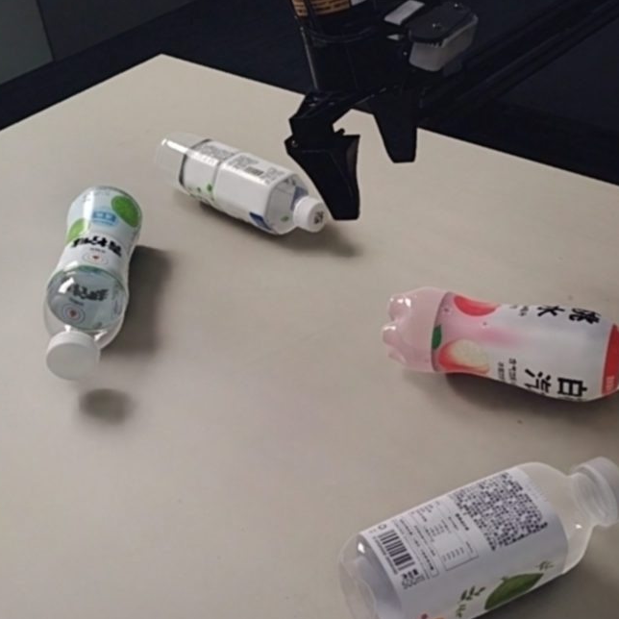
Query: Please determine whether the spot at pixel <294, 530> is closer to the camera than the small bottle @ <428, 579>.
A) No B) Yes
Result: A)
Query: Estimate the distance between the camera and the spot at pixel <43, 540>.
A) 0.655m B) 0.455m
Result: A)
Query: At what distance from the camera does the spot at pixel <85, 106> appear?
A) 1.871m B) 1.218m C) 2.874m D) 0.793m
Result: B)
Query: depth check: the spot at pixel <408, 557> vs the spot at pixel <171, 476>, which is farther
A) the spot at pixel <408, 557> B) the spot at pixel <171, 476>
Result: B)
Query: Quick check: how far is the spot at pixel <267, 601> from the small bottle @ <428, 579>?
A) 0.120m B) 0.057m
Result: A)
Query: From this vantage point, how far off is the spot at pixel <267, 601>?
A) 0.595m B) 1.478m C) 0.938m
Result: A)
